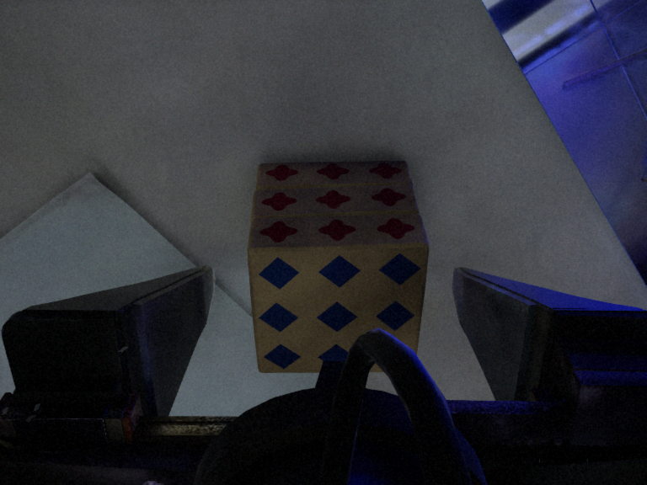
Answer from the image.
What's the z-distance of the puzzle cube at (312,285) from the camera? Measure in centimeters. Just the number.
20.2
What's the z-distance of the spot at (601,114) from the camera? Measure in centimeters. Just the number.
103.2
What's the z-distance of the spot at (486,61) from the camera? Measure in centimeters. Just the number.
21.8
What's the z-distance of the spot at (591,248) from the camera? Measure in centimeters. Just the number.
26.6
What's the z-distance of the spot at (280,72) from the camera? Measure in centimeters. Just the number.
22.0
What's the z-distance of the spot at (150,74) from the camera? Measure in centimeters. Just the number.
22.0
